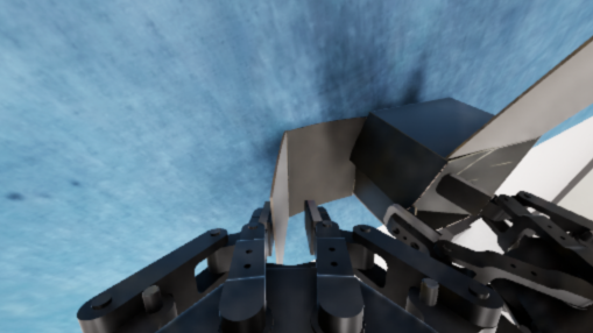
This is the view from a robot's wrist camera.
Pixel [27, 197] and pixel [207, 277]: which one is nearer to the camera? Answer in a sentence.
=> Checking pixel [27, 197] against pixel [207, 277], the one with less depth is pixel [207, 277].
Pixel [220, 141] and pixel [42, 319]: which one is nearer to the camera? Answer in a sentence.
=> Checking pixel [220, 141] against pixel [42, 319], the one with less depth is pixel [220, 141].
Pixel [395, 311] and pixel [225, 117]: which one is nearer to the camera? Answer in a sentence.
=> Checking pixel [395, 311] against pixel [225, 117], the one with less depth is pixel [395, 311].
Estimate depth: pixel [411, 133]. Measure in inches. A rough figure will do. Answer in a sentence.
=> The depth of pixel [411, 133] is 7 inches.
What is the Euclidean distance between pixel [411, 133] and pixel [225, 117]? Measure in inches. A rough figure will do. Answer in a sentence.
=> The 3D distance between pixel [411, 133] and pixel [225, 117] comes to 6 inches.
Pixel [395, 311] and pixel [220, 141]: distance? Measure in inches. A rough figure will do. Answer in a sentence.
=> In the real scene, pixel [395, 311] and pixel [220, 141] are separated by 6 inches, point to point.
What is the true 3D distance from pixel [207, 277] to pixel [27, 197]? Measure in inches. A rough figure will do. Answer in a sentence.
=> Pixel [207, 277] and pixel [27, 197] sit about 6 inches from each other.
